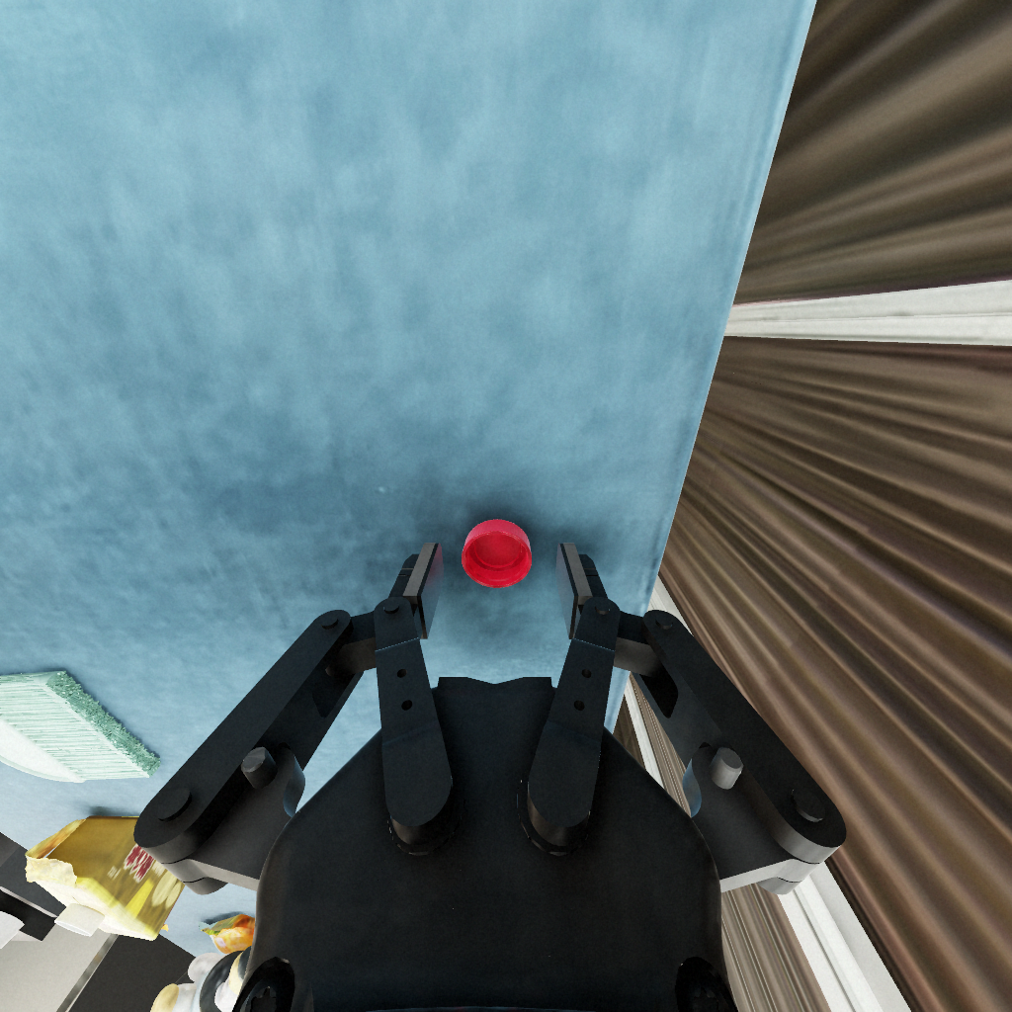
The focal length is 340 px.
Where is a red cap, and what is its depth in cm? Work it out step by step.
Position in the image: (508, 548)
Edge pixels: (461, 553), (531, 553)
Span in pixels = 531 - 461 = 70 px
Actual span ≈ 3.2 cm
Distance = focal length * actual span / span in pixels = 340 * 3.2 / 70 = 15.5 cm
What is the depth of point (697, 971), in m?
0.051
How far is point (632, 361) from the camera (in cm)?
12.8
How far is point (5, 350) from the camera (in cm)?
13.1
